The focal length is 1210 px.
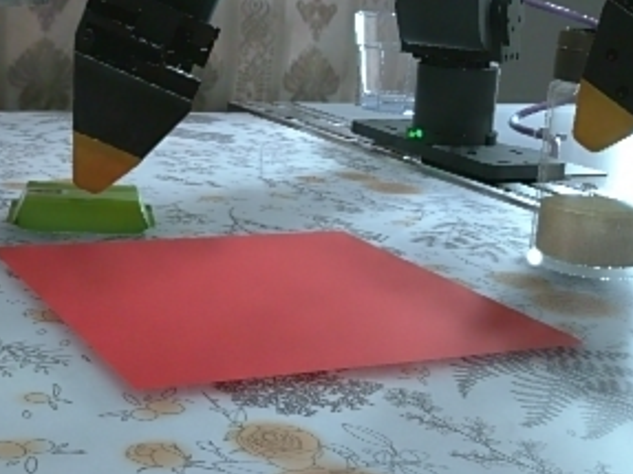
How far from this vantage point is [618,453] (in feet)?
1.305

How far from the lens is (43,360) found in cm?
43.3

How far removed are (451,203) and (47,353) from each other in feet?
1.284

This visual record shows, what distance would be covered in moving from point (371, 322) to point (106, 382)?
0.128 meters

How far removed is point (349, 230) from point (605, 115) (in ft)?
0.578

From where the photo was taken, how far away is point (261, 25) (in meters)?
1.204

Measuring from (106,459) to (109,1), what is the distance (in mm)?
274

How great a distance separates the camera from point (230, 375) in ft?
1.394

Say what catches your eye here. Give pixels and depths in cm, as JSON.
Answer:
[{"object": "green small packet", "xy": [36, 199], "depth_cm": 61.4}]

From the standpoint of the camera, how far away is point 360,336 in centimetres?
48.2

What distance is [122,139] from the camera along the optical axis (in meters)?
0.567

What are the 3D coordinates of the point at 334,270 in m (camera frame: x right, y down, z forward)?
(0.008, 0.016, 0.580)

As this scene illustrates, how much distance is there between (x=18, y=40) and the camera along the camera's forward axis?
108.9 cm

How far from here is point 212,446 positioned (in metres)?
0.372

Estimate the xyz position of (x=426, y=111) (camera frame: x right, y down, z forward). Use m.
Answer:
(0.083, -0.095, 0.924)
